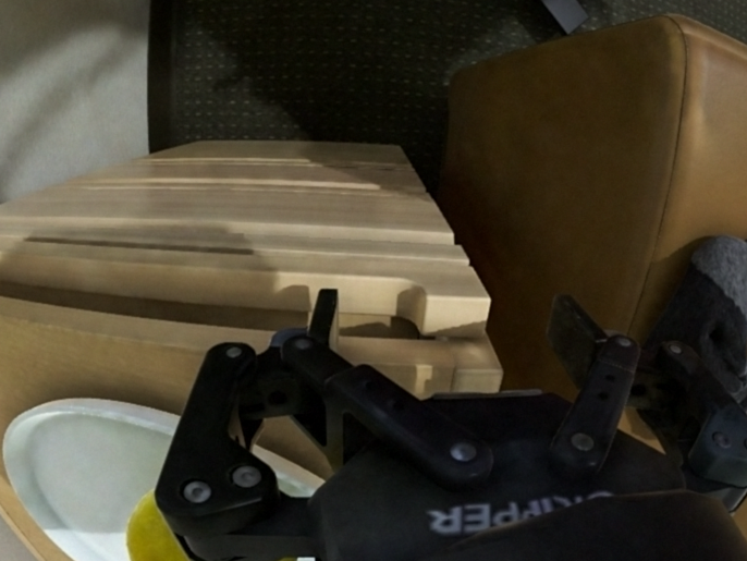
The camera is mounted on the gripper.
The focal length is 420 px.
> How far left/right must the TCP travel to sit in line with point 466,150?
Right: 9.6 centimeters
> How far across, left or right, is point 644,223 from the jaws?
Right: 10.2 centimeters
> Should the end effector go left or right so it's aligned with point 592,133?
Right
> I want to know how far point 592,133 is from the camera.
Around 22.3 centimeters
> What's the camera depth reading for point 644,223?
Around 17.4 centimeters
